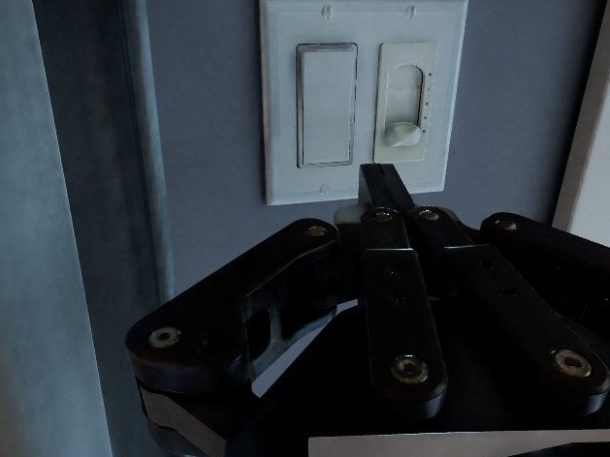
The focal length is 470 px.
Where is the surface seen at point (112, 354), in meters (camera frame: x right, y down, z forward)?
(-0.099, 0.065, 0.241)

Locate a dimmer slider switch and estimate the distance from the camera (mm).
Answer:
[392,136], 272 mm

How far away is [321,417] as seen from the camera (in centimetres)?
7.4

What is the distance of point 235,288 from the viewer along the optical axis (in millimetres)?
99

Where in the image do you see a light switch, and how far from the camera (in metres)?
(330, 76), 0.253 metres

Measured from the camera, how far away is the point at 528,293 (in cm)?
8.9

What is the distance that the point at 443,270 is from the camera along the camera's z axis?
104mm

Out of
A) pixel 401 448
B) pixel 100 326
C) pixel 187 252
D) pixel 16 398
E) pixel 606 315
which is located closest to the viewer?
pixel 401 448

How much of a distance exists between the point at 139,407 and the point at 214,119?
164 mm

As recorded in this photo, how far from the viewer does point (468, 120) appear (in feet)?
0.956

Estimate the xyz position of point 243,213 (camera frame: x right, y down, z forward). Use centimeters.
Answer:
(-3.7, -0.9, 28.4)

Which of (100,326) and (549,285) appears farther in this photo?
(100,326)

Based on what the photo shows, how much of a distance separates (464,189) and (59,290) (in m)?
0.251

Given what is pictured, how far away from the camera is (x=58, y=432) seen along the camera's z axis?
152 millimetres

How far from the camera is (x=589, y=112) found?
0.983ft

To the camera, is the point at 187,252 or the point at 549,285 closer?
the point at 549,285

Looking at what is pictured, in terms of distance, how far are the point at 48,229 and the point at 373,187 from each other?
0.096m

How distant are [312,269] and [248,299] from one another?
0.078 feet

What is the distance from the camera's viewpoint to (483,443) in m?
0.065
